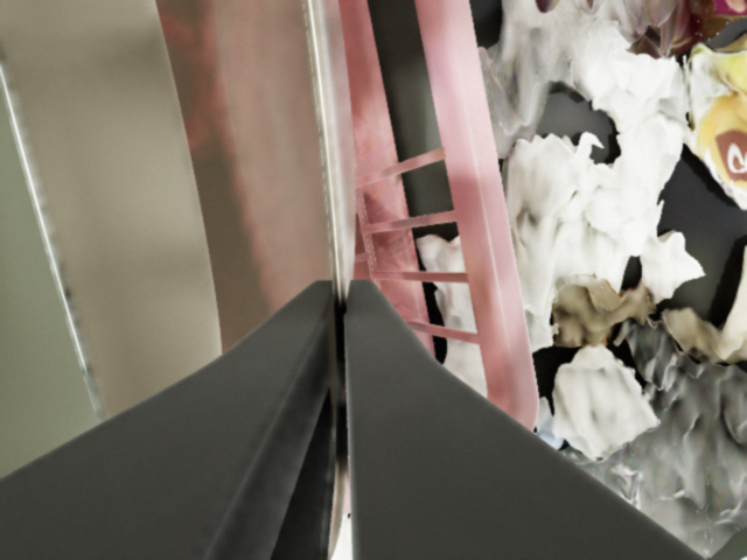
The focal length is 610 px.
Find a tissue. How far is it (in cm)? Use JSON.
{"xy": [619, 200], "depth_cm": 34.3}
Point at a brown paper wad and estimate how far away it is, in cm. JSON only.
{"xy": [583, 296], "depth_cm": 34.3}
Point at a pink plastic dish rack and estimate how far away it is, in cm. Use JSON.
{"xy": [493, 338], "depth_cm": 23.1}
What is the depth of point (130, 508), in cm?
2.8
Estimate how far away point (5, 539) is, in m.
0.026
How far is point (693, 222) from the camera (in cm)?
38.5
